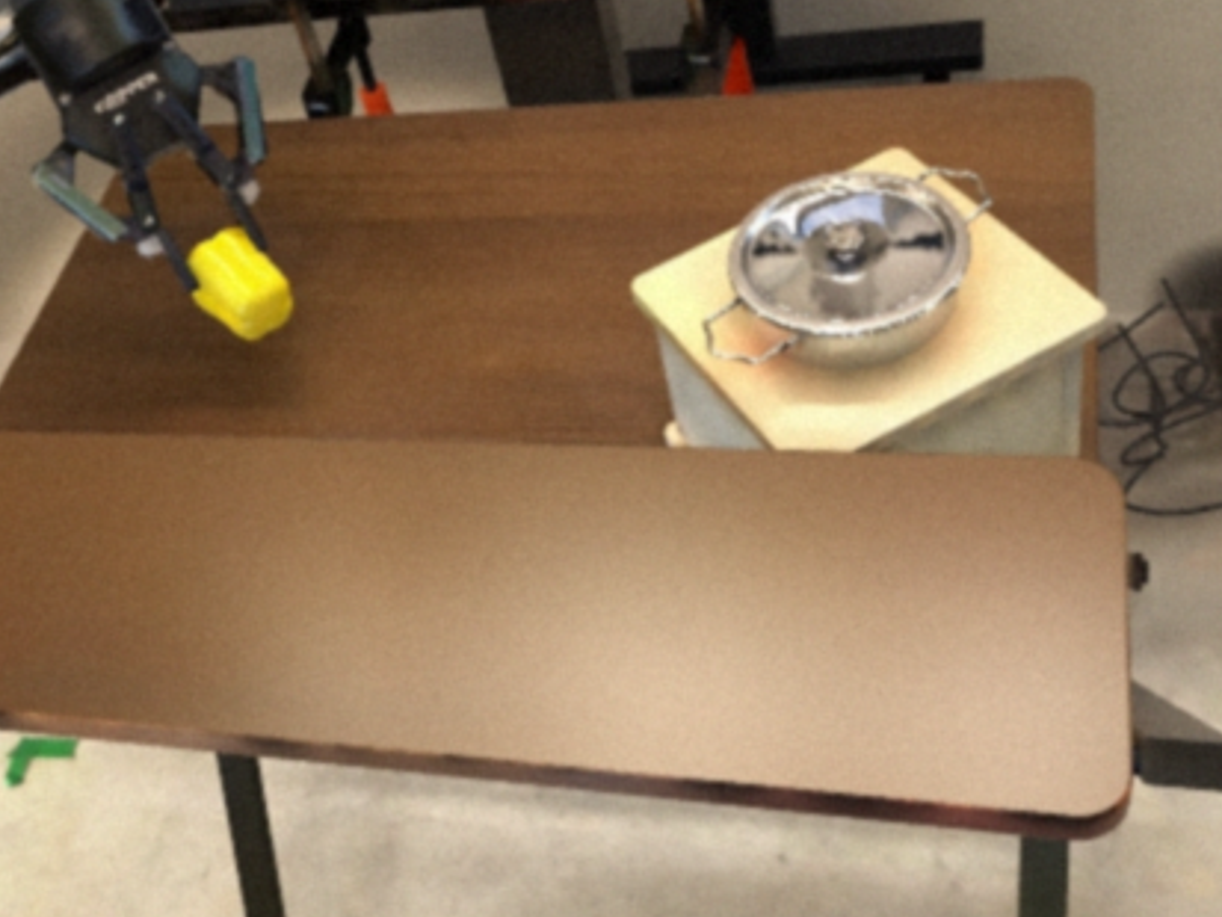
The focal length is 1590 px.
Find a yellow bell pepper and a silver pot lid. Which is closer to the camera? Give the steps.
Yellow bell pepper: at (247, 282), depth ~ 87.6 cm
Silver pot lid: at (892, 267), depth ~ 65.8 cm
Depths: 65.8 < 87.6
Closer: silver pot lid
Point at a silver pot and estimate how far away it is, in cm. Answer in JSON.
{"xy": [859, 356], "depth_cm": 65.7}
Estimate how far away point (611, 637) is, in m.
0.591
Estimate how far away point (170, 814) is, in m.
1.613
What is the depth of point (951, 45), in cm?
197.9
